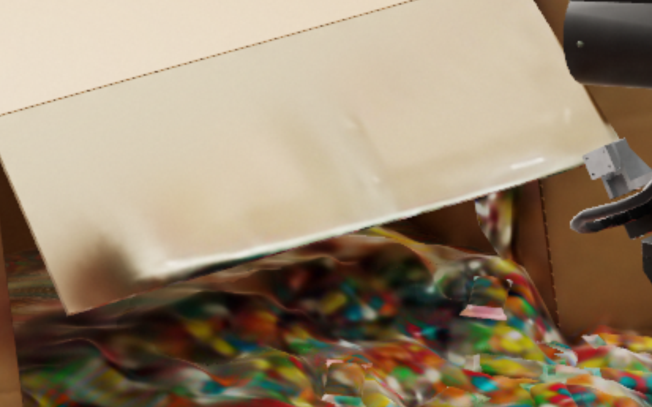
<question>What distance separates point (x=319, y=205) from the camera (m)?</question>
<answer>The estimated depth of point (x=319, y=205) from the camera is 2.07 metres.</answer>
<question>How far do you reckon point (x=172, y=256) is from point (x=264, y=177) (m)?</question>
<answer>As the crow flies, point (x=172, y=256) to point (x=264, y=177) is 0.09 metres.</answer>
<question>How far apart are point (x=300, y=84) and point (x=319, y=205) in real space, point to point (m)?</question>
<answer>From point (x=300, y=84) to point (x=319, y=205) it is 0.09 metres.</answer>
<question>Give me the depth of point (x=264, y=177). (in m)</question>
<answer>Relative to the camera, point (x=264, y=177) sits at a depth of 2.07 metres.</answer>
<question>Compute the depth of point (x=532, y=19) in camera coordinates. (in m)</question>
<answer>The z-distance from the camera to point (x=532, y=19) is 2.21 metres.</answer>
